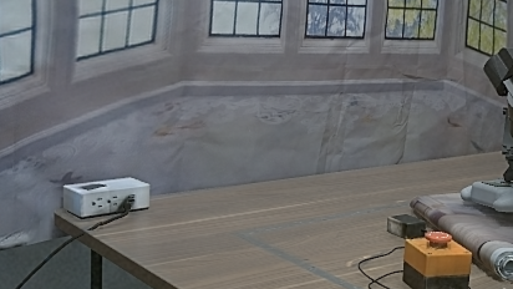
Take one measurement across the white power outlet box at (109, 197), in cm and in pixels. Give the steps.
Real size: about 15.3 cm
Edges: (63, 203), (149, 192)
Size in the image = sqrt((149 - 63)^2 + (203 - 192)^2) = 87 px
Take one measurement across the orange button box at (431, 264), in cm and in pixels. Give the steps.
Real size: about 9.9 cm
Edges: (403, 263), (470, 267)
Size in the image = sqrt((470 - 403)^2 + (267 - 263)^2) = 67 px
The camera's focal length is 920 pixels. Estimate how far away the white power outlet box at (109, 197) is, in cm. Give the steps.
Distance from the camera = focal length * real size / size in the image = 920 * 15.3 / 87 = 161.8 cm
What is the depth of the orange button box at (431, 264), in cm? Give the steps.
Distance from the camera = focal length * real size / size in the image = 920 * 9.9 / 67 = 135.9 cm
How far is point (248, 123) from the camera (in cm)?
185.4
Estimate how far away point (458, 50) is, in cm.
219.9
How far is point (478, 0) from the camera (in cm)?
222.8
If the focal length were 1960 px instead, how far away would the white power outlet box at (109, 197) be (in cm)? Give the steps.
Distance from the camera = focal length * real size / size in the image = 1960 * 15.3 / 87 = 344.7 cm
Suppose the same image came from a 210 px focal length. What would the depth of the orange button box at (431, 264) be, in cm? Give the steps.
Distance from the camera = focal length * real size / size in the image = 210 * 9.9 / 67 = 31.0 cm
